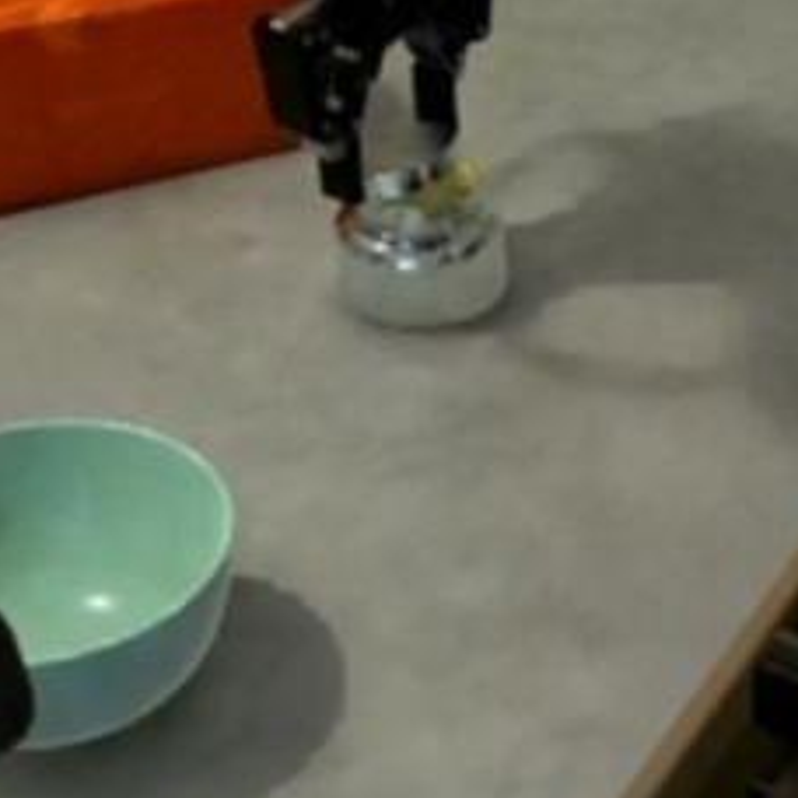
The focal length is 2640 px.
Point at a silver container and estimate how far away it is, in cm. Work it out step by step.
Location: (439, 243)
Edge pixels: (336, 290), (503, 226)
Span in pixels = sqrt((503 - 336)^2 + (290 - 226)^2) = 179 px
Physical span: about 8.6 cm
Depth = focal length * physical span / span in pixels = 2640 * 8.6 / 179 = 126.8 cm
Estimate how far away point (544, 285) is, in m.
1.272
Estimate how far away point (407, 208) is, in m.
1.217
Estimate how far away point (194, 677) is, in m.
1.034
